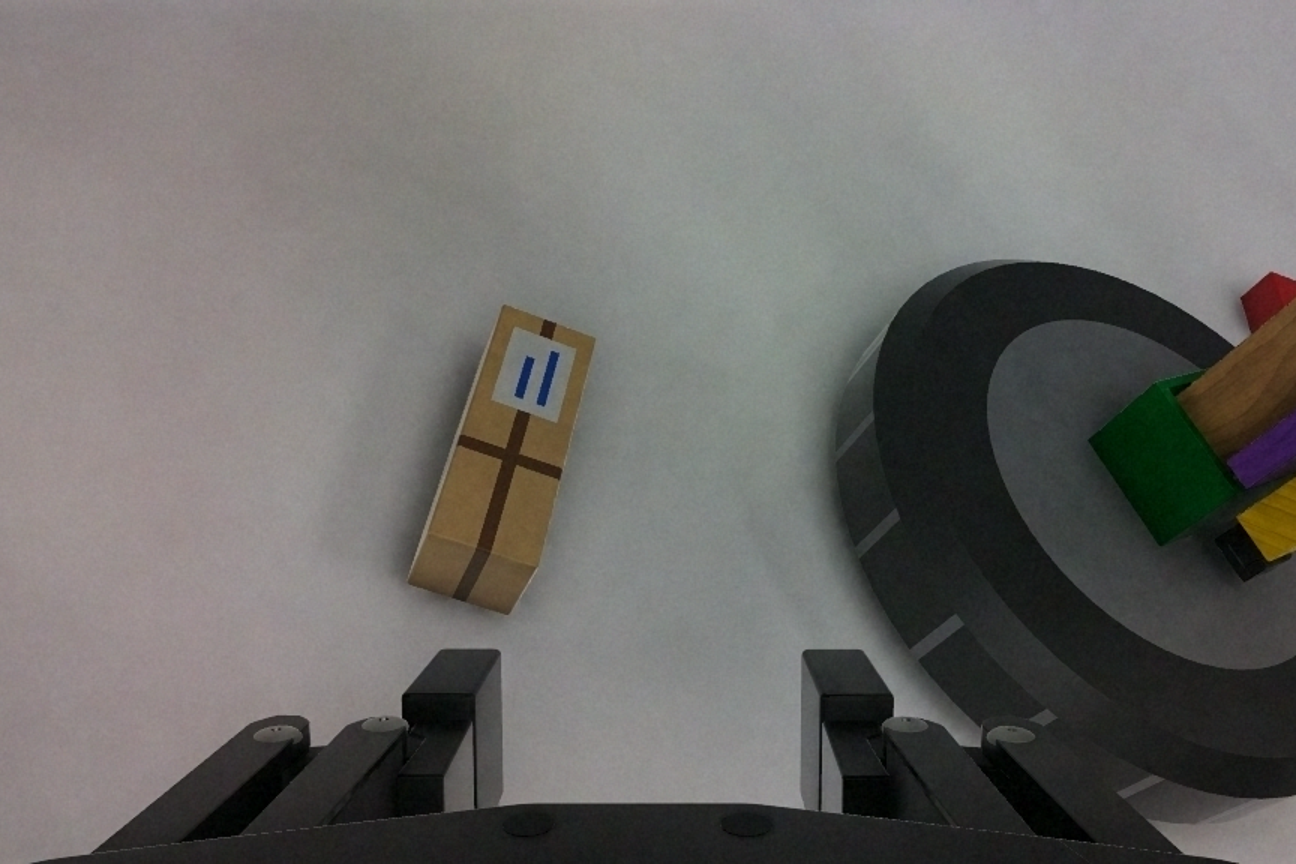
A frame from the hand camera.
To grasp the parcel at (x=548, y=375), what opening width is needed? 2.3 centimeters
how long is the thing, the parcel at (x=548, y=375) 6.7 centimeters
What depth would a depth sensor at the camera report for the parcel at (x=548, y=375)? 25.8 centimeters
